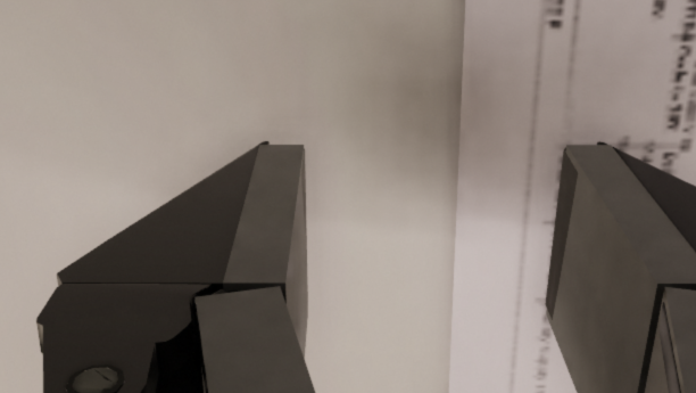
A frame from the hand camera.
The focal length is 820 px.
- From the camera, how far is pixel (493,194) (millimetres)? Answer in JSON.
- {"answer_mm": 135}
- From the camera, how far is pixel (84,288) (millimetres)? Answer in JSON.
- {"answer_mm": 78}
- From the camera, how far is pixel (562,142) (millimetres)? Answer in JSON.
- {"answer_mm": 130}
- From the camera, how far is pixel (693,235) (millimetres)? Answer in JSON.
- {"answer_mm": 88}
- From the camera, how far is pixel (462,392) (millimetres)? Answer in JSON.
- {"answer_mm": 153}
